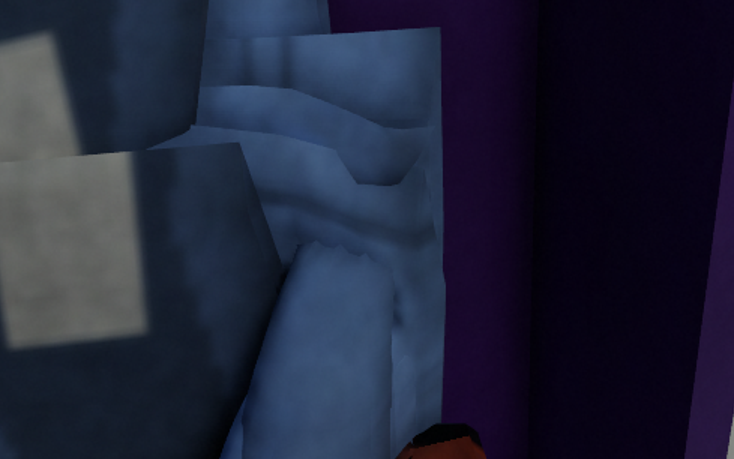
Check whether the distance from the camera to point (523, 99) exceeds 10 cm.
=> Yes
